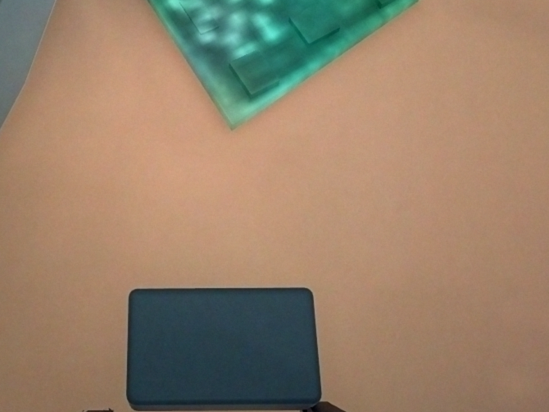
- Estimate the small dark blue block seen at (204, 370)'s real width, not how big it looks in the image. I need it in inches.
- 0.5 in
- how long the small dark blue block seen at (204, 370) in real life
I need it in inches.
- 0.8 in
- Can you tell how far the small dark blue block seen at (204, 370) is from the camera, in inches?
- 3.1 in
